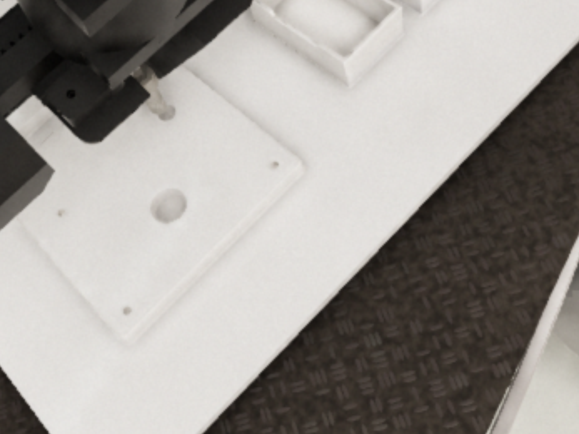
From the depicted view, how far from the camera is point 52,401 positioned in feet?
1.016

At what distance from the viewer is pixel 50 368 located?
31.6 centimetres

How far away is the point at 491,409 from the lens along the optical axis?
28.8 centimetres

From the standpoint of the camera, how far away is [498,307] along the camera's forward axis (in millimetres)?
302

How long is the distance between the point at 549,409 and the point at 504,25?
577 mm

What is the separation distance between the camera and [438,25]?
0.351m

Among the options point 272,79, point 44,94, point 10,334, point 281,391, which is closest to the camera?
point 44,94

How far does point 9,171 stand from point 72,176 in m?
0.128

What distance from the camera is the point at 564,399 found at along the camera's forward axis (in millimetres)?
813

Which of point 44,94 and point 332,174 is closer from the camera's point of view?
point 44,94

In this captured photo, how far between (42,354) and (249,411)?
3.77 inches

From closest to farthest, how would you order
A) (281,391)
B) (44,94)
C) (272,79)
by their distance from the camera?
(44,94)
(281,391)
(272,79)

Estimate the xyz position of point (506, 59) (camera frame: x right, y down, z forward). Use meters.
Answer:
(0.097, -0.072, 0.337)

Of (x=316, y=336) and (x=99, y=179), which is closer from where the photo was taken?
(x=316, y=336)

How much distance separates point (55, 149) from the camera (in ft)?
1.153

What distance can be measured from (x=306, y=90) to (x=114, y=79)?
0.473ft

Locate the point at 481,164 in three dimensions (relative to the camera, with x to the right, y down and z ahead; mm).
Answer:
(83, -23, 327)

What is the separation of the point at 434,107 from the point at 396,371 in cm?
11.8

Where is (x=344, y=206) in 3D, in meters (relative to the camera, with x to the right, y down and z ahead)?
(0.024, -0.005, 0.322)

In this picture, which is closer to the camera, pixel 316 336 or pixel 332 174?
pixel 316 336

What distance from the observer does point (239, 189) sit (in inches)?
12.80

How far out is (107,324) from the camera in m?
0.319

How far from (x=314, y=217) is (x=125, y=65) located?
0.128 meters
